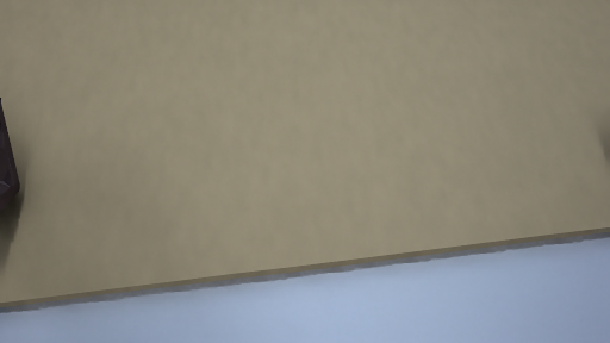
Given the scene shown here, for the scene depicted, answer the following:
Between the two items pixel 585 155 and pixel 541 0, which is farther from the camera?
pixel 541 0

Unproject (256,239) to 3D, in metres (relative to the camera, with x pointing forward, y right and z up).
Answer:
(0.099, -0.007, -0.010)

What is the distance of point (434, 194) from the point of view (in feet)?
0.34

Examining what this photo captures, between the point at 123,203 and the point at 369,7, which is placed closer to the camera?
the point at 123,203

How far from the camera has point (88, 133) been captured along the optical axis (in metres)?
0.11

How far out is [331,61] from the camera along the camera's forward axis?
11.8 cm

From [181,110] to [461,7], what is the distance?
0.06 meters

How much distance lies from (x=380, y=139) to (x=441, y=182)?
13 mm

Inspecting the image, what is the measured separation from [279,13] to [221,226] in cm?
4.7

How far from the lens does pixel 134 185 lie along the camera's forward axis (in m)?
0.10

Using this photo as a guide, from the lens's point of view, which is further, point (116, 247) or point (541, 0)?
point (541, 0)

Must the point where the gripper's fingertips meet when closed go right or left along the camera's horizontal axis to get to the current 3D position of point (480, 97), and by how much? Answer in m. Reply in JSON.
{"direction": "right", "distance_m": 0.029}

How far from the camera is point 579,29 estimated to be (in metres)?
0.12

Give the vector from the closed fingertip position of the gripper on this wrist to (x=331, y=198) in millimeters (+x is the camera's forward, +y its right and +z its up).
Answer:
(2, 3, -12)

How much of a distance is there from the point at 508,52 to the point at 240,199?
0.184 ft

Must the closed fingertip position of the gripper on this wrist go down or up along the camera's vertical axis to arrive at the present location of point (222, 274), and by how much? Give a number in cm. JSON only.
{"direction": "down", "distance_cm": 2.3}

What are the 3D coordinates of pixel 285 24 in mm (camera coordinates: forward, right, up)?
(124, -4, 28)

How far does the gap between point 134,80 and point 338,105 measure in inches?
1.48

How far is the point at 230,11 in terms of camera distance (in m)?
0.13

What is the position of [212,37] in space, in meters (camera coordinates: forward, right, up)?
(0.122, -0.017, 0.025)

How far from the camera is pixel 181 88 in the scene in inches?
4.57

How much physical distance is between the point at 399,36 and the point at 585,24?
0.115 ft

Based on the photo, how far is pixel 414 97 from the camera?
0.371ft

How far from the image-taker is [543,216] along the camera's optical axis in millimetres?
99

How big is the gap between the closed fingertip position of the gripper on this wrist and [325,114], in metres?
0.01
